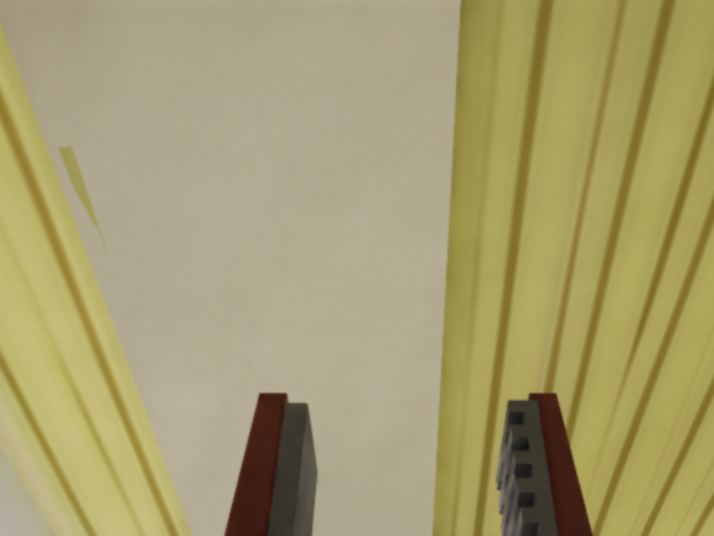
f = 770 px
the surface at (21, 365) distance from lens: 220 mm
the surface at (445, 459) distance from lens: 276 mm
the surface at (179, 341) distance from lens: 217 mm
